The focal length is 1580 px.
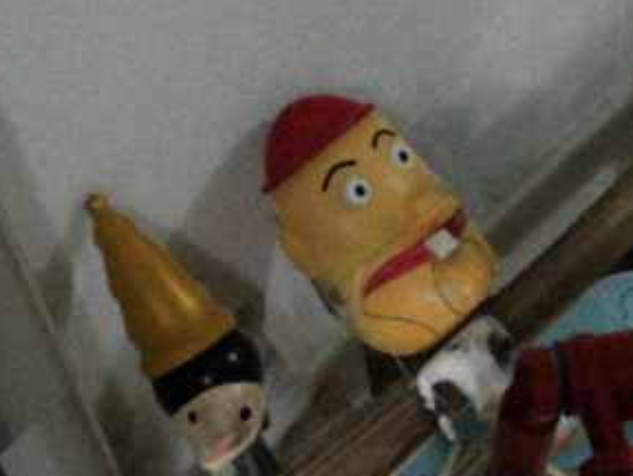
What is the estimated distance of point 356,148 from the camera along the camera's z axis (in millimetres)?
1423

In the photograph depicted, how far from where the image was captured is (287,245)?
1431 mm

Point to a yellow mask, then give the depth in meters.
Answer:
(358, 243), 1.413 meters

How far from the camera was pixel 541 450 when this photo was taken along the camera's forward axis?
43.75 inches

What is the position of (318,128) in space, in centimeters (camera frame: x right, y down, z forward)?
(0.2, -9.8, 142.5)

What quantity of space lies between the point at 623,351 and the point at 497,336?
0.422 metres

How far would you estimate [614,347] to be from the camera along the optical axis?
1057 mm

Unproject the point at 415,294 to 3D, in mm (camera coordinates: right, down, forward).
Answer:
(90, 51, 1439)

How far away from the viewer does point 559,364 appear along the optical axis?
105.6 centimetres

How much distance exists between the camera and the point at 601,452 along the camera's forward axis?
101.7 cm

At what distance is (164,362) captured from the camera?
132.2 cm

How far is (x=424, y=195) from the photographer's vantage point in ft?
4.667
